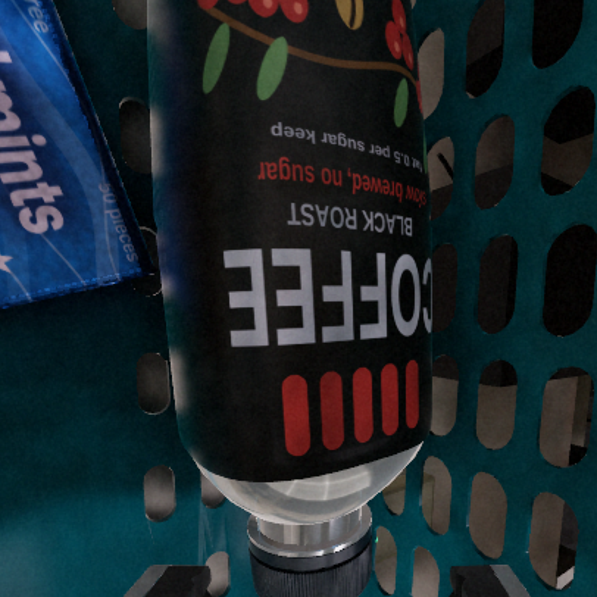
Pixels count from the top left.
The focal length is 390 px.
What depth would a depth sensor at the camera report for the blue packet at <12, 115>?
approximately 4in
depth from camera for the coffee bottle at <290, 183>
approximately 3in
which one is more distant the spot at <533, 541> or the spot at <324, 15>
the spot at <533, 541>
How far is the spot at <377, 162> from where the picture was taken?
approximately 4in
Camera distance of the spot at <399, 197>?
approximately 4in
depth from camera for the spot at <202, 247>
approximately 3in
